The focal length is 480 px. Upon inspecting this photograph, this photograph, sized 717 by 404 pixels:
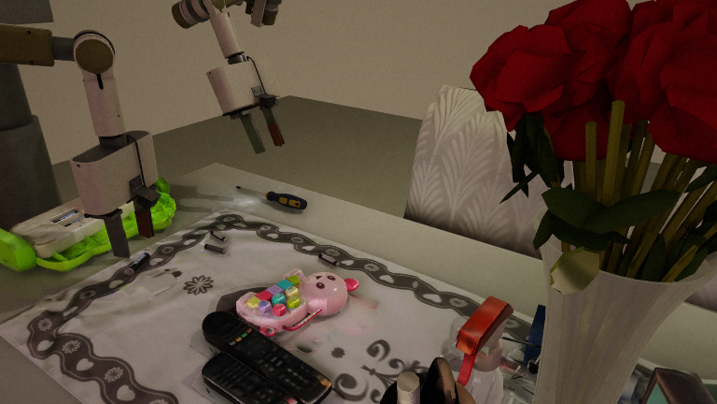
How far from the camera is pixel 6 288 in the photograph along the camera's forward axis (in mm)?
773

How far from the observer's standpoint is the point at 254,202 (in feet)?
3.495

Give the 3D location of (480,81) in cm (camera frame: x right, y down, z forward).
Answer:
(8.5, -8.4, 33.7)

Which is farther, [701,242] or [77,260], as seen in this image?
[77,260]

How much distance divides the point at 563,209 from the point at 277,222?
742 mm

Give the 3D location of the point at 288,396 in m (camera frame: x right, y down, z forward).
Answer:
(-0.083, 0.230, 0.571)

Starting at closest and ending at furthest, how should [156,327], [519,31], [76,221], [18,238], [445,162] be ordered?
[519,31] → [156,327] → [18,238] → [76,221] → [445,162]

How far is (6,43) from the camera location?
63.8 cm

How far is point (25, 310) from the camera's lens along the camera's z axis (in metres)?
0.722

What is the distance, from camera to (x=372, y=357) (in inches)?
25.56

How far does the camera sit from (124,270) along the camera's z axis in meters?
0.820

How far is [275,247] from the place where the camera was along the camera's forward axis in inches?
35.28

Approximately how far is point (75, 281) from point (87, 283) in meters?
0.025

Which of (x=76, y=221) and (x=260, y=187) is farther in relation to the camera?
(x=260, y=187)

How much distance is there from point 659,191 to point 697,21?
0.310ft

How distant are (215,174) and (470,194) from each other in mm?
627

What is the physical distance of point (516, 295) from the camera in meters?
0.779
